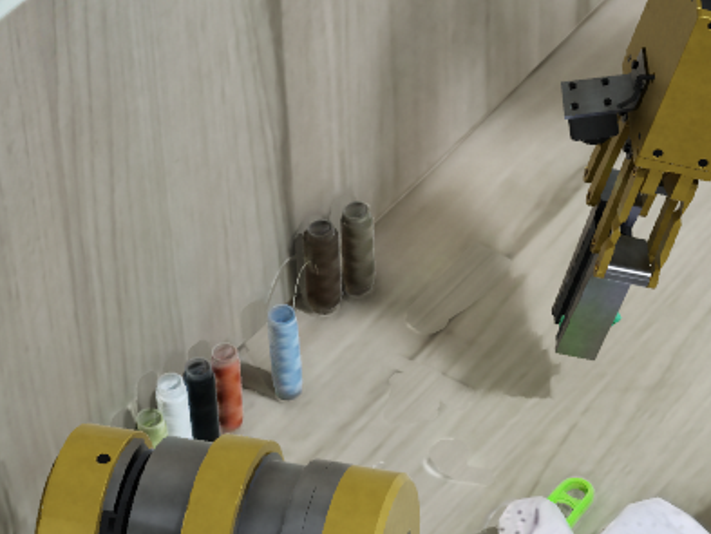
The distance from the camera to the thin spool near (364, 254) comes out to 1.8 meters.
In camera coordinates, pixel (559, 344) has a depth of 1.7 meters.
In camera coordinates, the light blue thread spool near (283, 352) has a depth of 1.7 meters.
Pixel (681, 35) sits 1.6 meters from the camera.
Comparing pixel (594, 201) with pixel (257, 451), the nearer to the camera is pixel (257, 451).
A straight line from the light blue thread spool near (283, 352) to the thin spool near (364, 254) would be 0.1 meters long.
